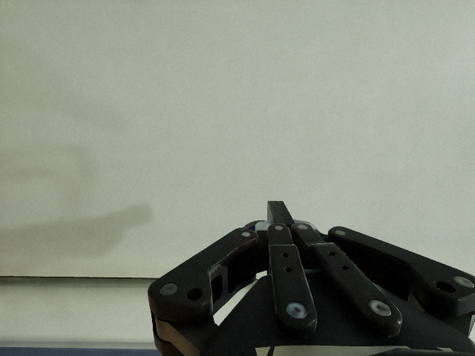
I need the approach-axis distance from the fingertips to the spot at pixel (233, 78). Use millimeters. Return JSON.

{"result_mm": 98}

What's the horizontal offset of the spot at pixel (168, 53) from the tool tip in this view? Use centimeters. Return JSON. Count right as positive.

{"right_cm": -9.3}

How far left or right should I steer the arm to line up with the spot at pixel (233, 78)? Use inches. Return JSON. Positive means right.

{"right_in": -1.1}

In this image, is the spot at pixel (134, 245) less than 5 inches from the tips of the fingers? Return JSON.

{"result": false}

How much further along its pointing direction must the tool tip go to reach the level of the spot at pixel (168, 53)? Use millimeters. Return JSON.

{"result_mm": 100}

